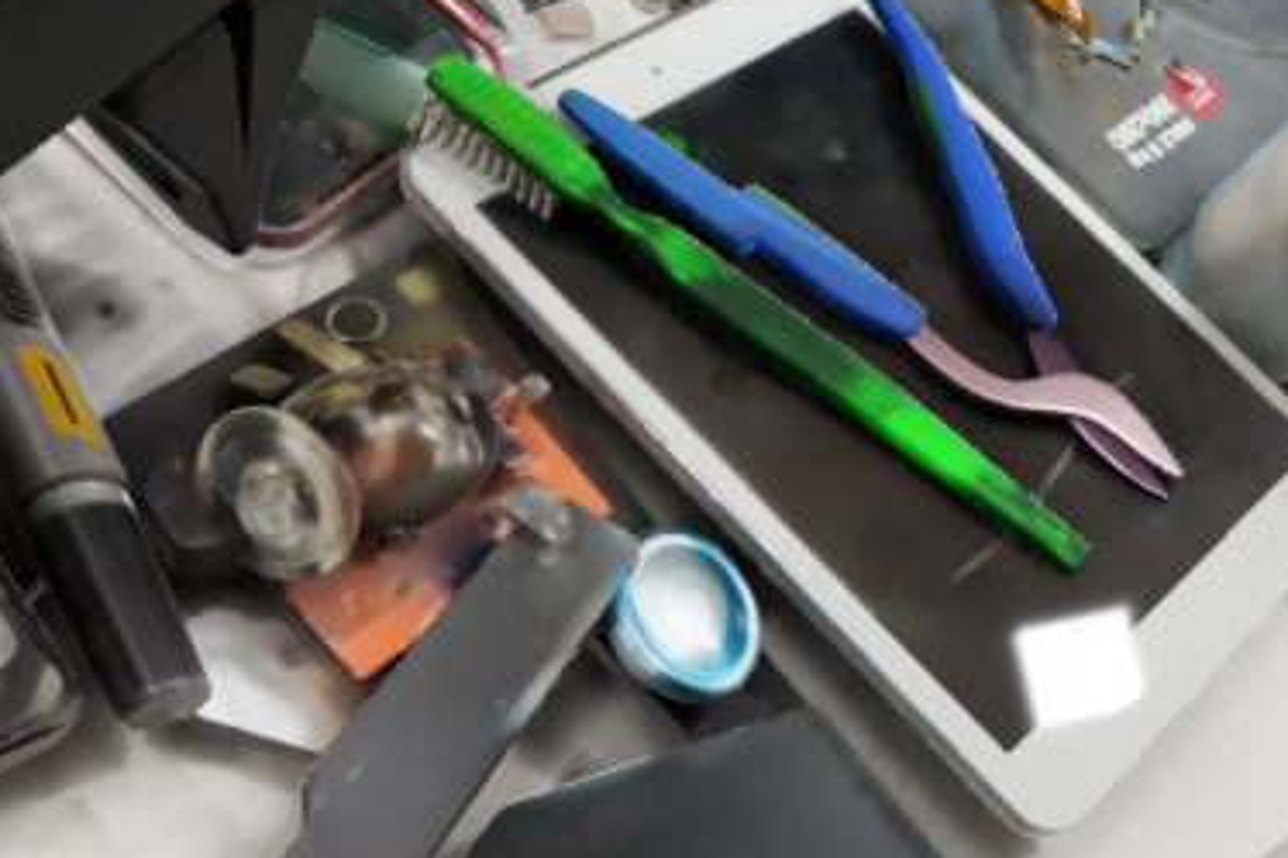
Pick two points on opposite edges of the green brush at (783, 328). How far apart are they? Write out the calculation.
Real span ≈ 15.7 cm
Endpoints: (424, 85), (1042, 503)
Span in pixels = sqrt((1042 - 424)^2 + (503 - 85)^2) = 746 px
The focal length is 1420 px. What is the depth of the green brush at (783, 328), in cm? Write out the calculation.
Distance = focal length * real span / span in pixels = 1420 * 15.7 / 746 = 29.9 cm
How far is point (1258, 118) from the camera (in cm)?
39.4
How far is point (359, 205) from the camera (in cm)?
31.2
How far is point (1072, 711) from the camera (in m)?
0.29
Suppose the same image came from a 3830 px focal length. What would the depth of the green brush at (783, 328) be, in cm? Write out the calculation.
Distance = focal length * real span / span in pixels = 3830 * 15.7 / 746 = 80.6 cm
